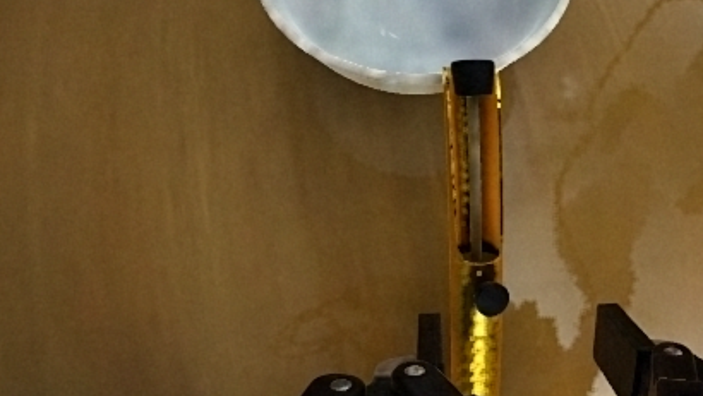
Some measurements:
The horizontal and vertical correction to target the gold desoldering pump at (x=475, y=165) is 1.7 centimetres to the left and 5.6 centimetres up.
The lateral and vertical move bringing the gripper in line with the surface at (x=148, y=247) is 16.9 centimetres to the left and 1.2 centimetres up.
To reach the surface at (x=559, y=180), the hand has to go right.
The fingertips would come level with the gold desoldering pump after a forward move of 0.7 centimetres.
